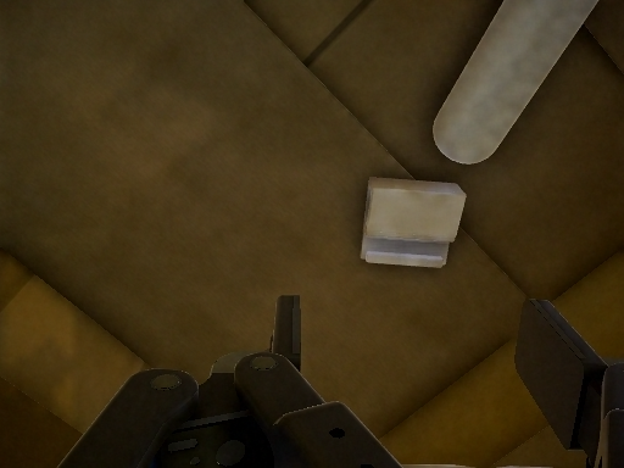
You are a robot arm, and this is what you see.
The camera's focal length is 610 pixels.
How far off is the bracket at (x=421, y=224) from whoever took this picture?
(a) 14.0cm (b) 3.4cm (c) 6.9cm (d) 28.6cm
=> d
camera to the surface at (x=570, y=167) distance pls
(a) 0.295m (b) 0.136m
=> a
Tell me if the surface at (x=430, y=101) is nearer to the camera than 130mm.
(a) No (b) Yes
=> a
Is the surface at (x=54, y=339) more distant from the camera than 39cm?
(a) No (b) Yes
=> a
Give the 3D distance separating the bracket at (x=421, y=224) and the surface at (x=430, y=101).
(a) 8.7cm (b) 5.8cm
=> b
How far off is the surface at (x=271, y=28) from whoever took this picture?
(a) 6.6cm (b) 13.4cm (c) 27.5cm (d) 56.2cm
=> c
